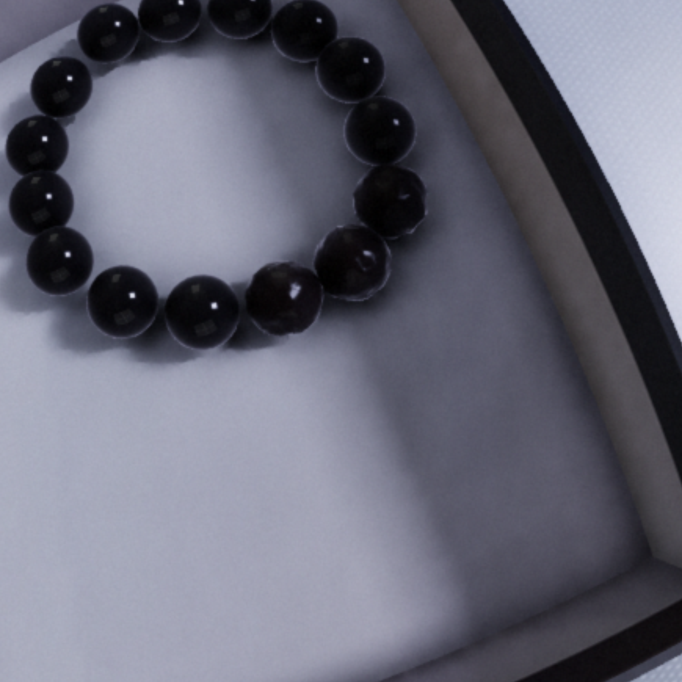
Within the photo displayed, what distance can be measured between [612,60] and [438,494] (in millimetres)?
112

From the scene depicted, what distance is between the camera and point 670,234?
137 mm

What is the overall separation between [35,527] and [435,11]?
0.453 feet

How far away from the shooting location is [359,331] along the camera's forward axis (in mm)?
133

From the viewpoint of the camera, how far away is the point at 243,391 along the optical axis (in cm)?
13.2

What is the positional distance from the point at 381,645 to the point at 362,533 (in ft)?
0.078

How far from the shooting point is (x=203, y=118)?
141 millimetres

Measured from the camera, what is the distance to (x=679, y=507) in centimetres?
10.4

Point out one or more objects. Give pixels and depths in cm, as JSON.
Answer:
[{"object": "black large bead bracelet", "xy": [386, 214], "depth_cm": 12.3}]

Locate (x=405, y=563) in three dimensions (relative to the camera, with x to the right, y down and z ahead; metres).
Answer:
(0.013, 0.044, 0.125)

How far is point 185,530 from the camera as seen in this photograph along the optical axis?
0.128 m

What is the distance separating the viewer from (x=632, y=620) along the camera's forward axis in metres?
0.099

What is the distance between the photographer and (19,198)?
125 millimetres

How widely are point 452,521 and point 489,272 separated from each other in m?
0.051

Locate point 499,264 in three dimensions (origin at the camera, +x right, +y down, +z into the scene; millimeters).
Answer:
(33, -16, 134)
